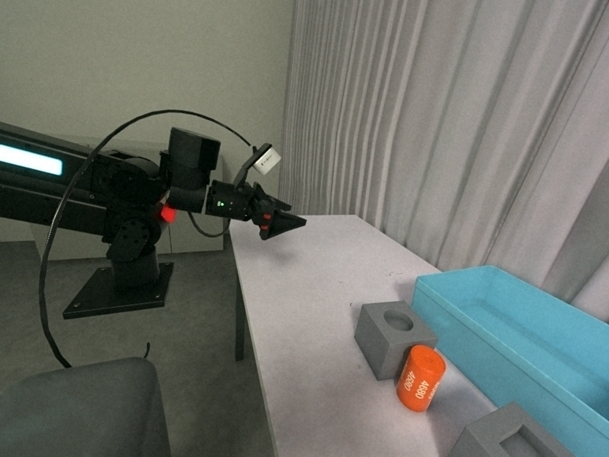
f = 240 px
For this photo, is point column 345, row 227 or the orange cylinder at column 412, row 386 closer to the camera?
The orange cylinder at column 412, row 386.
How far is point column 173, row 187 from me, looking through this camera?
Roughly 336 mm.
Please tell me whether point column 545, row 406 or point column 73, row 381 is farther from the camera.
Point column 545, row 406.
which is nearer, point column 181, row 192 or point column 45, row 269
Point column 45, row 269.
What is the distance between the camera and point column 451, row 332?
Roughly 428 mm.
